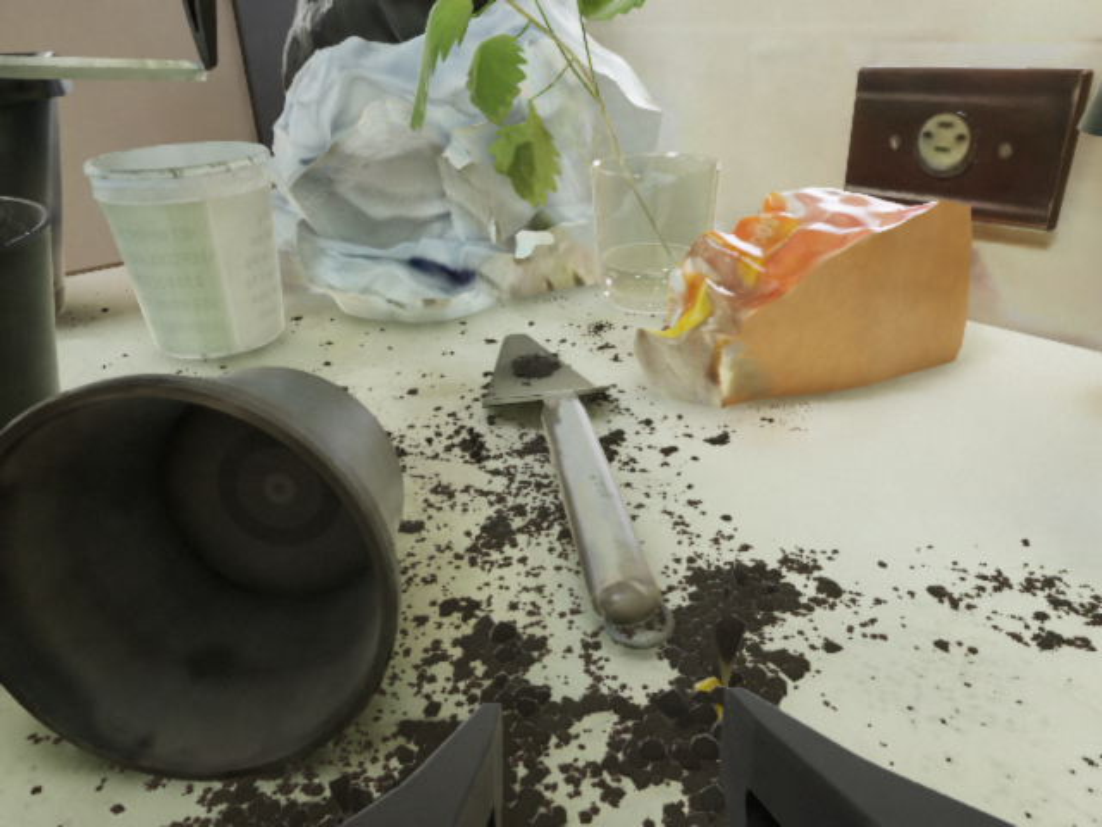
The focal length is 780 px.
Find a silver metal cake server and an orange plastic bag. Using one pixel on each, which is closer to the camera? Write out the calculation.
Silver metal cake server: pixel (606, 519), depth ≈ 26.2 cm
Orange plastic bag: pixel (865, 283), depth ≈ 33.9 cm
Compare the depths: 26.2 < 33.9
Closer to the camera: silver metal cake server
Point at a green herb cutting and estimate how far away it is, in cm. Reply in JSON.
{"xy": [524, 140], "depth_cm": 43.2}
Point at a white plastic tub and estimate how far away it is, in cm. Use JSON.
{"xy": [226, 242], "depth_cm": 41.8}
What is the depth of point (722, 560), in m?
0.269
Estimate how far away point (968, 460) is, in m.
0.322
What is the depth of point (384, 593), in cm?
18.0
